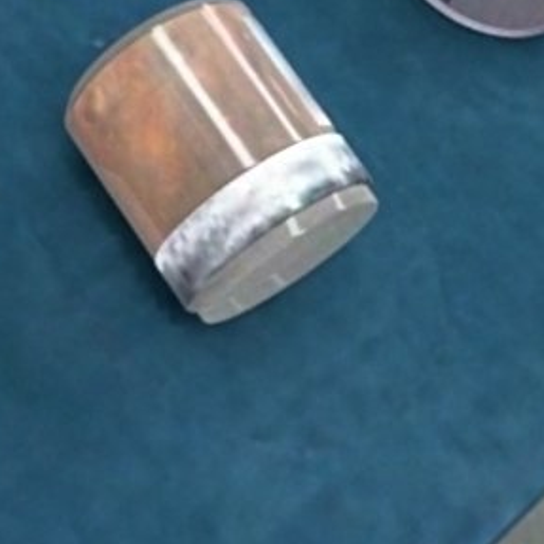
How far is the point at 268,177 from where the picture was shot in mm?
378

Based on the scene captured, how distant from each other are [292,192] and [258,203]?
10mm

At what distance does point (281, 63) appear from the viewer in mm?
403

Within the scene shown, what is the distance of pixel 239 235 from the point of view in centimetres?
37.7

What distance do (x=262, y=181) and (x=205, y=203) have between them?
0.70 inches

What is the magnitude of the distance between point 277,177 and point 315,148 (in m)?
0.017

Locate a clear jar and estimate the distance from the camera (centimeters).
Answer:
(209,97), 38.3 centimeters

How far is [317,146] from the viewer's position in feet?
1.271

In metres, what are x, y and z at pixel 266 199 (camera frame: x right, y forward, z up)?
(-0.002, 0.376, 0.021)

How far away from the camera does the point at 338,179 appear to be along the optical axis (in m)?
0.385

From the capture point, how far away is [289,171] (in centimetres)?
37.9

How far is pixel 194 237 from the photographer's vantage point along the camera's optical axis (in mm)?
383

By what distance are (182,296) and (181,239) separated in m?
0.021

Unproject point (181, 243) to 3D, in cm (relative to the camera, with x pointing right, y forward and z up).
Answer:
(-2.7, 38.7, 0.8)

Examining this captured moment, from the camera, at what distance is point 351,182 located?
1.273 ft
